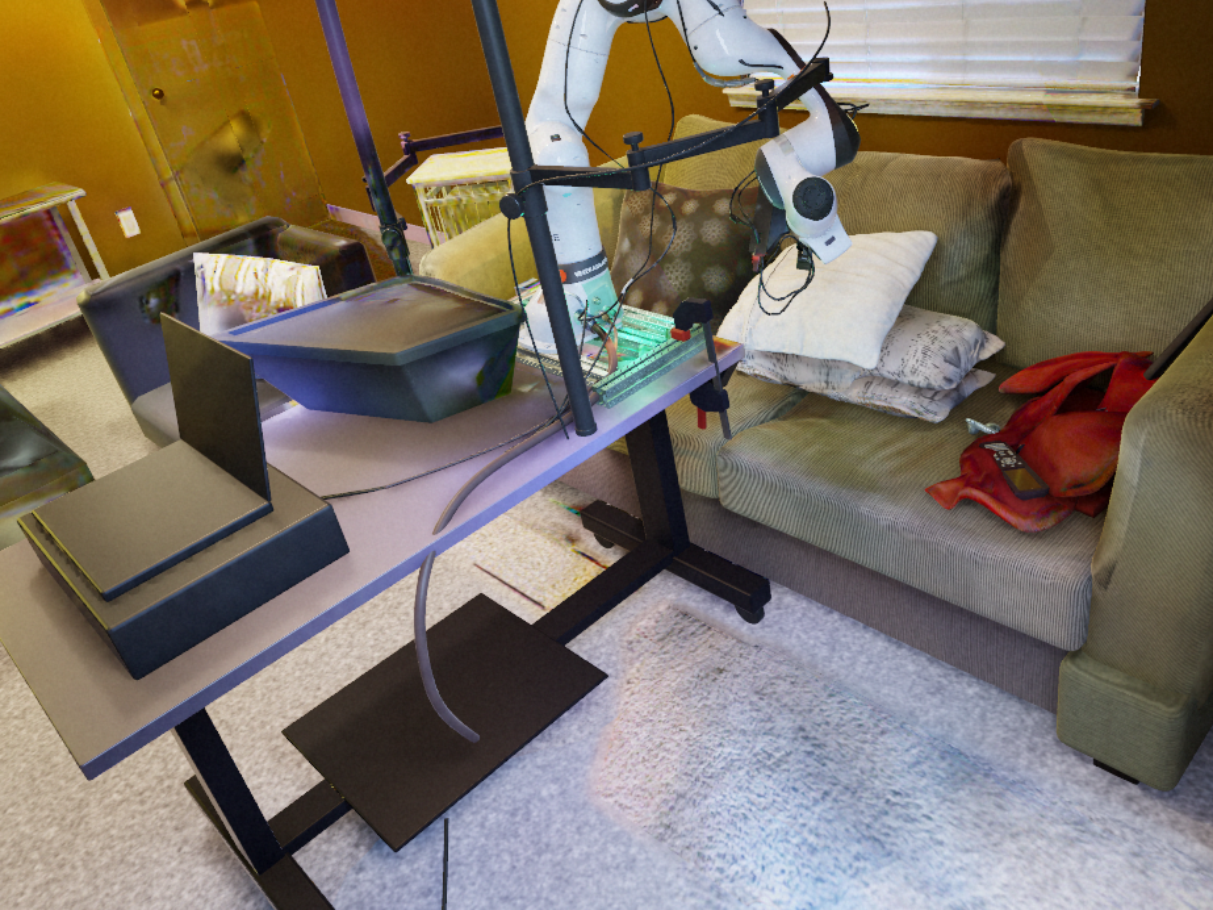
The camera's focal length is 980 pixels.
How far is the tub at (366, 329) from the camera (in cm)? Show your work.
Physical span ≈ 55.3 cm
Edges: (232, 327), (516, 358)
Span in pixels = √((516 − 232)² + (358 − 327)²) = 286 px
Depth = focal length × physical span / span in pixels = 980 × 55.3 / 286 = 189.5 cm
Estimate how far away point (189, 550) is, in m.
1.346
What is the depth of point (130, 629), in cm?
125.5
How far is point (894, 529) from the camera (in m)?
1.820
